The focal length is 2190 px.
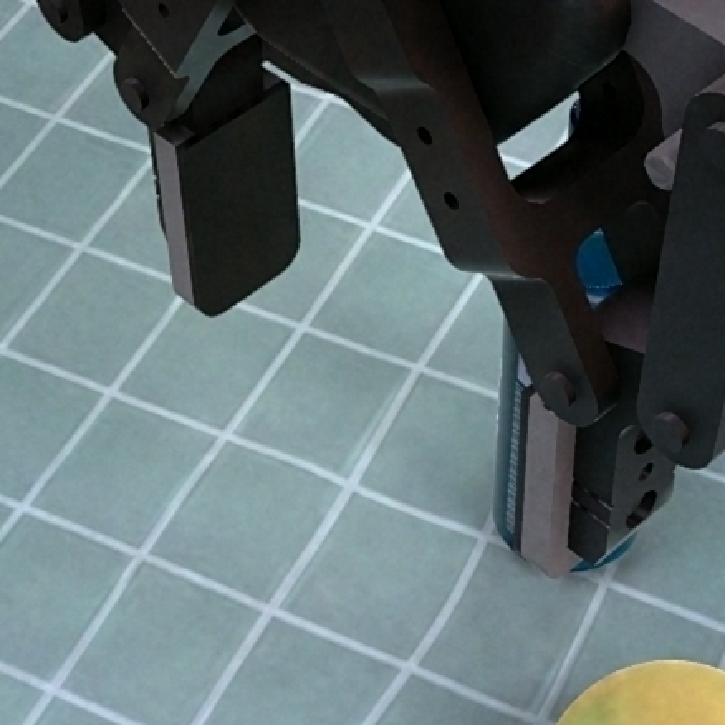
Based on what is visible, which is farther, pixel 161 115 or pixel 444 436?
pixel 444 436

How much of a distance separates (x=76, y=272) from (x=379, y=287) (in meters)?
0.092

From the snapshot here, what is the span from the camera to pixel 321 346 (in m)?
0.642

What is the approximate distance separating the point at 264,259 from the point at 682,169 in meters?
0.126

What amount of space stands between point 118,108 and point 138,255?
6.8 centimetres

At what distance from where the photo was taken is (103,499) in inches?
23.81

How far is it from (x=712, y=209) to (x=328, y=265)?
428 mm

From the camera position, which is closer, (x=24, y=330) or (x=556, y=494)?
(x=556, y=494)

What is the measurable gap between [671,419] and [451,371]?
0.371 meters

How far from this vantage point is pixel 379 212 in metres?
0.679

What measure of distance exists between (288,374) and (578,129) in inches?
14.00

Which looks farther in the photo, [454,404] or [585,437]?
[454,404]

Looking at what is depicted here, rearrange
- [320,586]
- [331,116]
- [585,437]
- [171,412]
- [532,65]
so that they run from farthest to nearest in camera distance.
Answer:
[331,116] → [171,412] → [320,586] → [585,437] → [532,65]

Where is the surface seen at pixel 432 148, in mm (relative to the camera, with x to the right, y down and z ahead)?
(8, -26, 263)

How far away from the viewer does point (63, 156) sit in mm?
695

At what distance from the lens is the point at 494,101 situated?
10.22 inches

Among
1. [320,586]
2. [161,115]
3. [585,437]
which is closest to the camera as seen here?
[585,437]

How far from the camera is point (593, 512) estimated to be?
11.83 inches

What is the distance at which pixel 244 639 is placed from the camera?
1.885 ft

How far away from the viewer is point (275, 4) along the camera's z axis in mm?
283

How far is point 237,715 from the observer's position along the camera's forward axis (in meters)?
0.559

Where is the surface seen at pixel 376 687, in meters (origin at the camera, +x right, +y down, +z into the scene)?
(0.004, 0.084, 0.565)

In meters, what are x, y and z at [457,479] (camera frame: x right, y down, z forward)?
(0.027, 0.033, 0.610)
